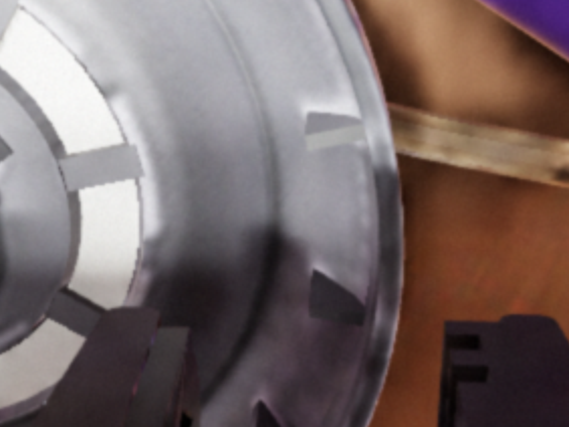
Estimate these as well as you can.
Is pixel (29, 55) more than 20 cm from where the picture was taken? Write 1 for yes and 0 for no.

0

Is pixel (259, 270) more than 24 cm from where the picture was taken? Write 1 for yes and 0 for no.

0

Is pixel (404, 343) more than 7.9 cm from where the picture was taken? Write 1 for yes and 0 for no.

1

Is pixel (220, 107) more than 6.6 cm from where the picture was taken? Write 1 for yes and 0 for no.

1

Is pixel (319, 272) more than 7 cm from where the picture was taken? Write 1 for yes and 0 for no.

1

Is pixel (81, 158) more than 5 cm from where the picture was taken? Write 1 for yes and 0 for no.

1

